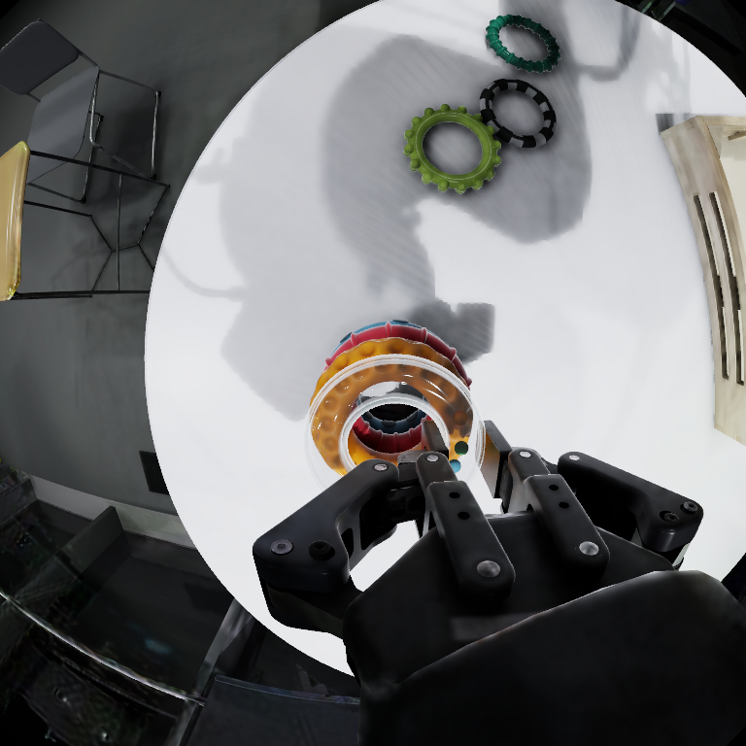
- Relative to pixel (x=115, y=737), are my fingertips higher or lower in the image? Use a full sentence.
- In the image, the fingertips appear higher than pixel (x=115, y=737).
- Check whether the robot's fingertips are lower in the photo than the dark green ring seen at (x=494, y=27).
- Yes.
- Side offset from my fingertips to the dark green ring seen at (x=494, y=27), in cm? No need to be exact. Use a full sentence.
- With respect to the gripper tips, the lateral displacement of the dark green ring seen at (x=494, y=27) is 5 cm right.
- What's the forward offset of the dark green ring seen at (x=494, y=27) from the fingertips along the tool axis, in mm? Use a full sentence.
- The approach depth from the fingertips to the dark green ring seen at (x=494, y=27) is about 78 mm.
